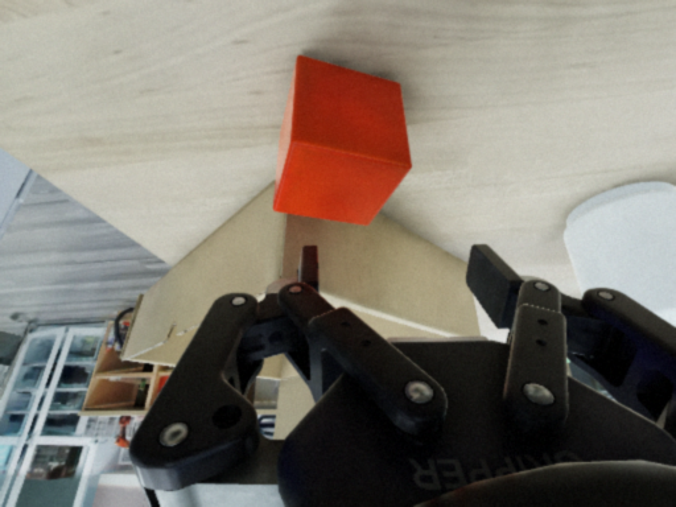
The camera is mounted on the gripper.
How far the fingers are from the spot at pixel (470, 104)?
[A] 5 inches
[B] 8 inches
[C] 13 inches
[D] 4 inches
[D] 4 inches
How far the fingers are from the spot at pixel (242, 16)?
[A] 5 inches
[B] 2 inches
[A] 5 inches
How far the fingers are from the spot at pixel (152, 13)?
[A] 10 inches
[B] 6 inches
[B] 6 inches
